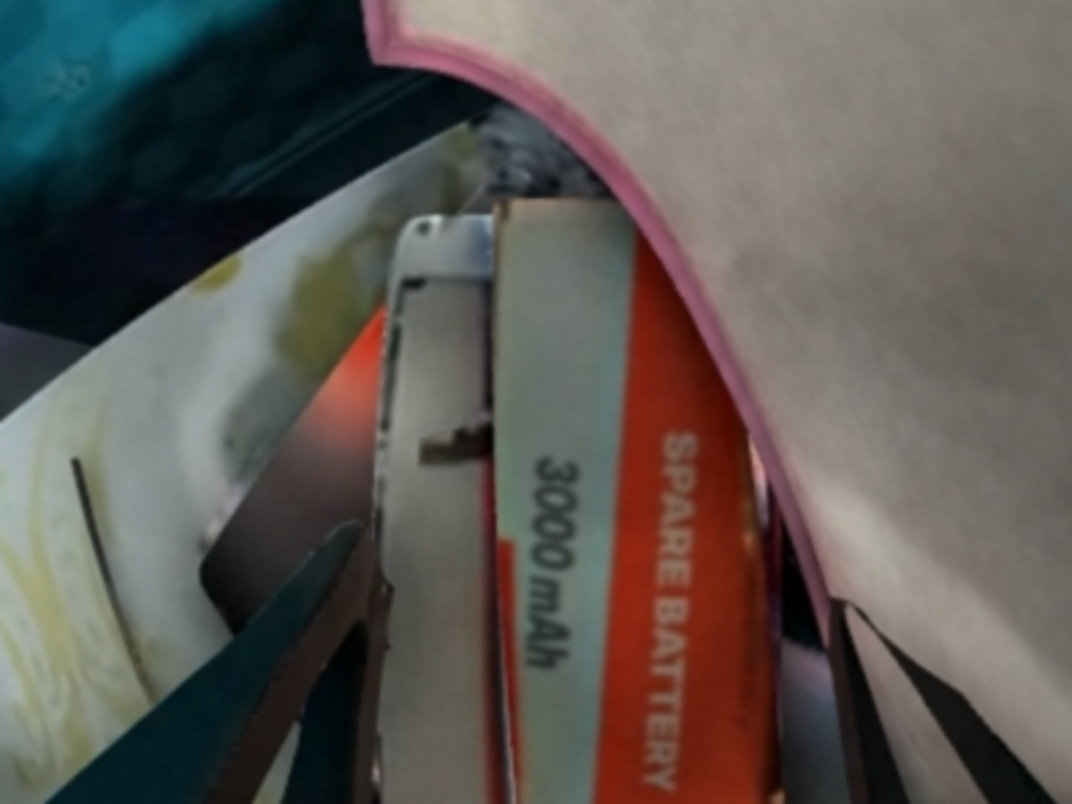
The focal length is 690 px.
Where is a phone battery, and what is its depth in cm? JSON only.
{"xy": [658, 702], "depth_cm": 10.7}
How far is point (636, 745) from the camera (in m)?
0.10
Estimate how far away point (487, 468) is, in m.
0.12
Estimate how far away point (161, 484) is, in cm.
12.3
